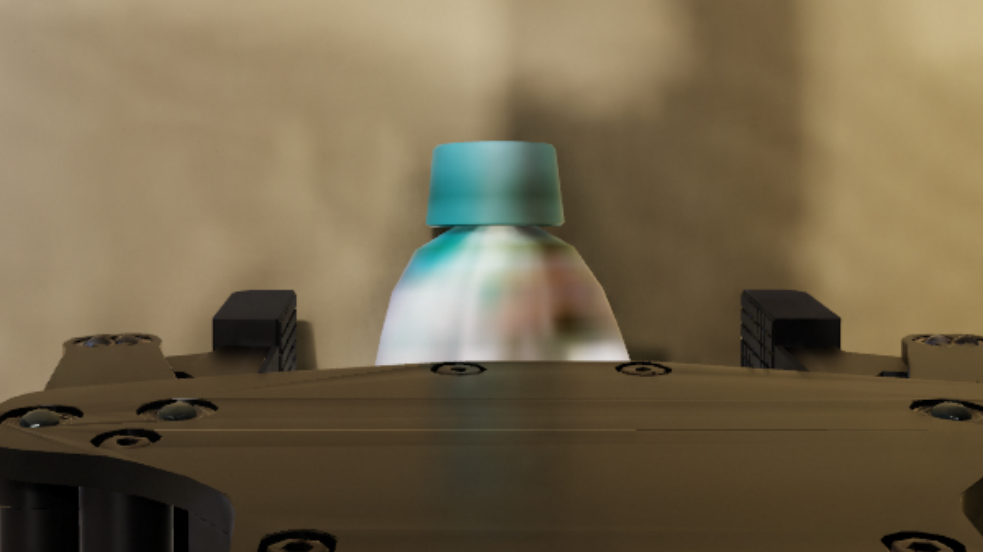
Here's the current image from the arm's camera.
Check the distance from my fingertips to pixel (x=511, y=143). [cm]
2.8 cm

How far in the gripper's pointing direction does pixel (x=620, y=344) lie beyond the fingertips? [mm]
11 mm

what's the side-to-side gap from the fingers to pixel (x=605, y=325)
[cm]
1.2 cm right

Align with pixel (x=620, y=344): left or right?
right

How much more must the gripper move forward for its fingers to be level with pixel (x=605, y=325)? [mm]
9 mm

